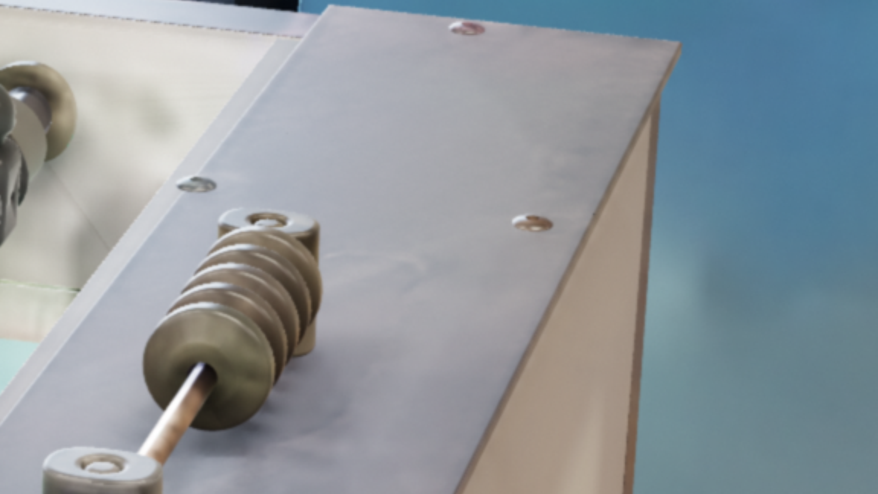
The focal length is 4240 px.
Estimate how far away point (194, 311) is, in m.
0.978
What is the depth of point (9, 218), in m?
1.260
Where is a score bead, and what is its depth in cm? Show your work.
Location: (166, 346)
Endpoints: (152, 332), (266, 399)
Span in pixels = √((266 - 152)² + (399 - 332)²) = 132 px
Actual span ≈ 3.1 cm
Distance = focal length · actual span / span in pixels = 4240 · 3.1 / 132 = 99.6 cm
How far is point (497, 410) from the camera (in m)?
1.025
